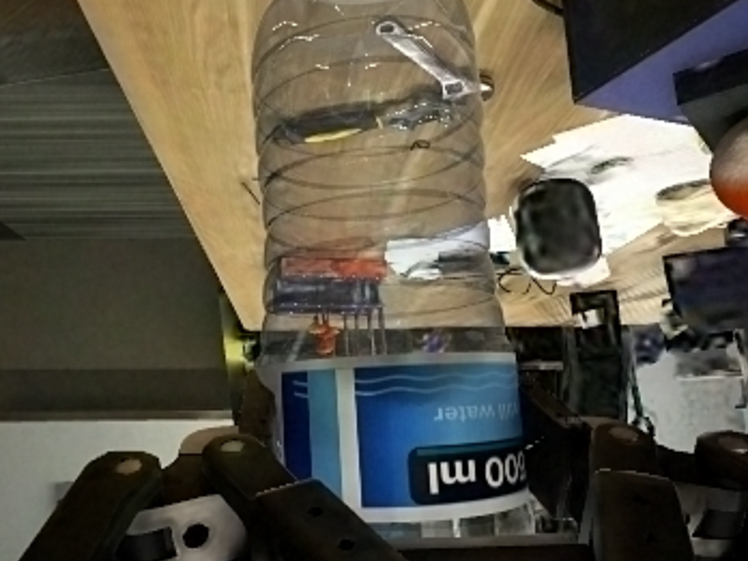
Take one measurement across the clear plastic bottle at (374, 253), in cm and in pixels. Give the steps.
True size ≈ 5.5 cm
Edges: (264, 266), (489, 240)
Size in the image = √((489 - 264)² + (266 - 240)²) = 226 px
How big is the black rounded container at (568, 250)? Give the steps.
True size ≈ 11.7 cm
Edges: (548, 178), (564, 276)
Size in the image = √((564 - 548)² + (276 - 178)²) = 99 px
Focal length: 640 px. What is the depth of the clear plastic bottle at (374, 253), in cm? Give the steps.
Depth = focal length · true size / size in the image = 640 · 5.5 / 226 = 15.6 cm
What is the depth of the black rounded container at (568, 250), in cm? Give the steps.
Depth = focal length · true size / size in the image = 640 · 11.7 / 99 = 75.6 cm
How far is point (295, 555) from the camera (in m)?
0.088
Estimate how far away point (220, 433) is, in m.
0.136
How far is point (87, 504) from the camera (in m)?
0.103
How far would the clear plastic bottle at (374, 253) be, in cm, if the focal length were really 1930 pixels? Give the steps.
Depth = focal length · true size / size in the image = 1930 · 5.5 / 226 = 47.0 cm
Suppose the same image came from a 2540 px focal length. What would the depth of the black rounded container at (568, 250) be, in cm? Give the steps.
Depth = focal length · true size / size in the image = 2540 · 11.7 / 99 = 300.2 cm
